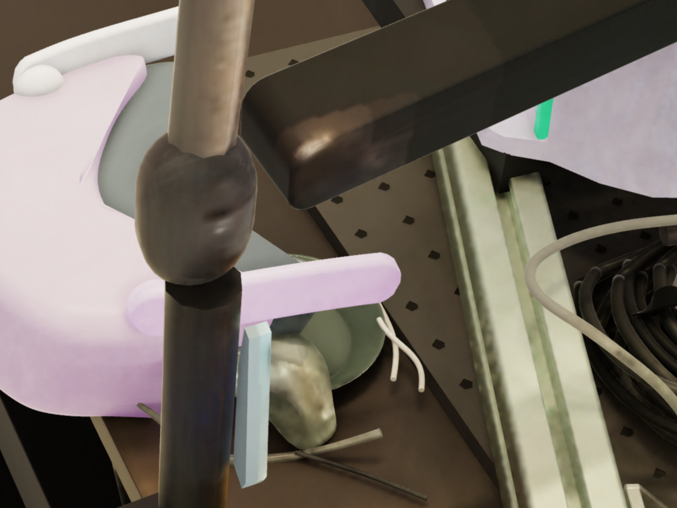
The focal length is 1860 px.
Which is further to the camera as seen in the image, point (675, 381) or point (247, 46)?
point (675, 381)

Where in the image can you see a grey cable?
[532,269]

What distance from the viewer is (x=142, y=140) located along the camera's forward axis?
2.700 ft

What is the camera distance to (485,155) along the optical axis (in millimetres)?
859

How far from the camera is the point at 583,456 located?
2.407 ft

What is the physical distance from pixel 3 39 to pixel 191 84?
0.524 meters

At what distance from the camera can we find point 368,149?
0.571m

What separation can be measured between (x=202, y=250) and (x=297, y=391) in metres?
0.261

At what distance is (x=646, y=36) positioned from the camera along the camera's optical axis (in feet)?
2.027

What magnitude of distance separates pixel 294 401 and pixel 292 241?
126 millimetres

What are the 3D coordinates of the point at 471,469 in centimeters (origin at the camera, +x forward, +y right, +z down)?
(79.1, 5.6, 9.1)

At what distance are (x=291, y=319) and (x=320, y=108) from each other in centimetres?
22.3

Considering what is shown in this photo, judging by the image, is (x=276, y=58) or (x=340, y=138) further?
(x=276, y=58)

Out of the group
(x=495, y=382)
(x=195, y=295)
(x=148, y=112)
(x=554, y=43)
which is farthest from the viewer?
(x=148, y=112)

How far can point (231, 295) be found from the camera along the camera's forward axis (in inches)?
21.35

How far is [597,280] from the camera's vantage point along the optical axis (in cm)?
84.1

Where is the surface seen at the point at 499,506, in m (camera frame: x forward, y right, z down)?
(0.777, 0.067, 0.106)

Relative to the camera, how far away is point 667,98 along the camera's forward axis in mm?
801
